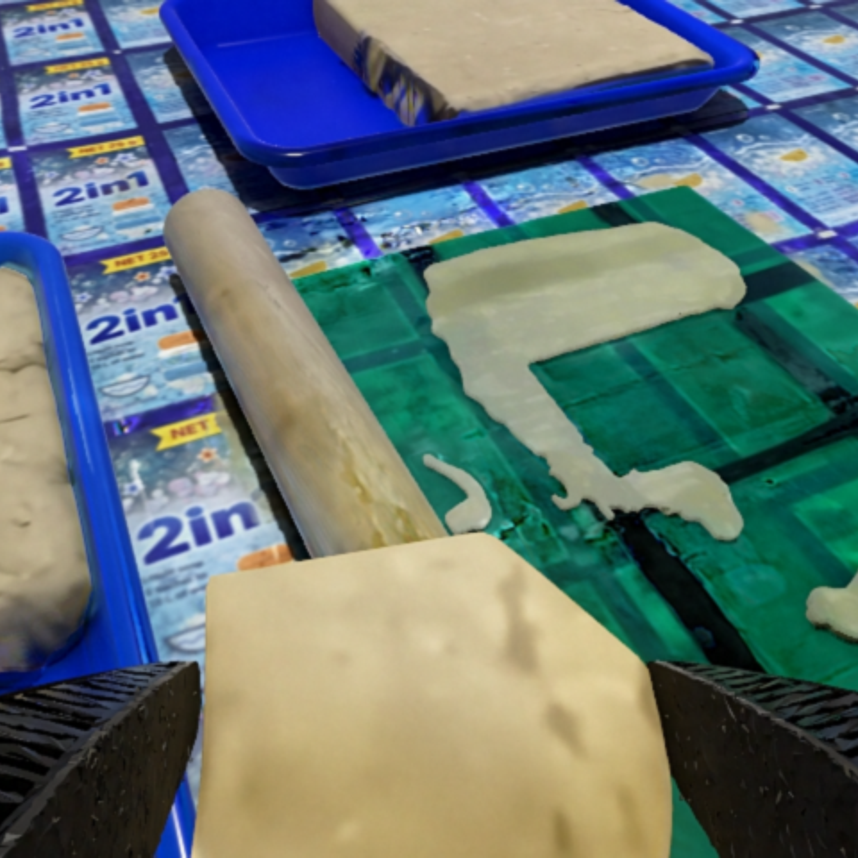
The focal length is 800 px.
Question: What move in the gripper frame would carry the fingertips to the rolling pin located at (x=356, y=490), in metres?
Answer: 0.011 metres left / 0.011 metres up / 0.117 metres forward

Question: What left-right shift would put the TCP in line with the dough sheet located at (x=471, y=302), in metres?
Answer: 0.042 metres right

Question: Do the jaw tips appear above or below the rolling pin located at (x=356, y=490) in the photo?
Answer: below

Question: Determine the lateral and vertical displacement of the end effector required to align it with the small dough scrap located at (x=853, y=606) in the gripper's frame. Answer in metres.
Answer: 0.153 metres right / 0.030 metres down

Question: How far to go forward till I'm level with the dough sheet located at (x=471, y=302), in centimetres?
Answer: 25.0 centimetres

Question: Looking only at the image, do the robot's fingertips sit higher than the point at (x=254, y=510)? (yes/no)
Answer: no

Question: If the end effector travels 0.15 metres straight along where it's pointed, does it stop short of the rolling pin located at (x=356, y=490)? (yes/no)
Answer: no

